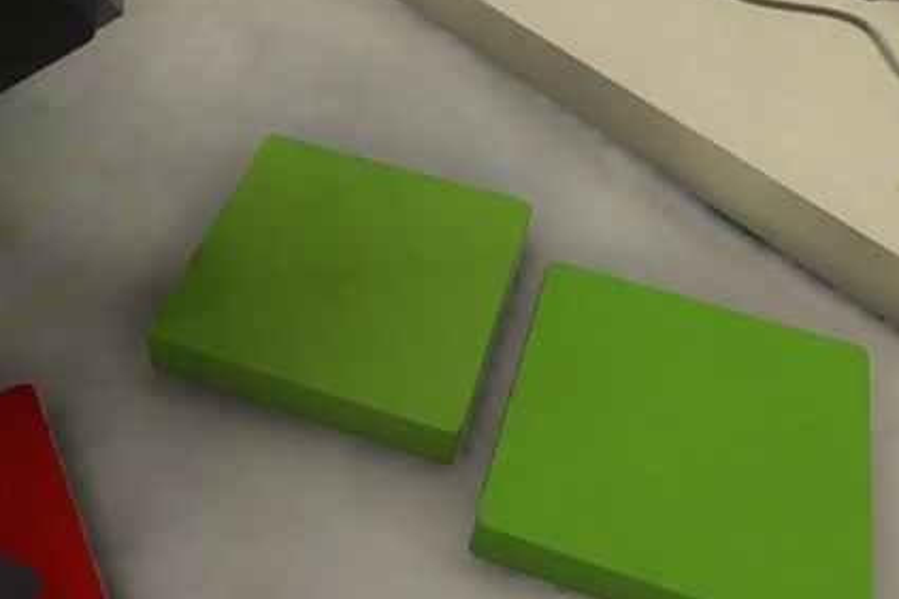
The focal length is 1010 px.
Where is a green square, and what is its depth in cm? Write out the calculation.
Position in the image: (748, 489)
Endpoints: (505, 414), (871, 521)
Apparent span = √((871 - 505)² + (521 - 414)²) = 381 px
Actual span ≈ 2.5 cm
Depth = focal length × actual span / apparent span = 1010 × 2.5 / 381 = 6.6 cm
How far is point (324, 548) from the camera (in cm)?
7.0
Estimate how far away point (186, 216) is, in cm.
9.3
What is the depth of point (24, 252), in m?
0.089
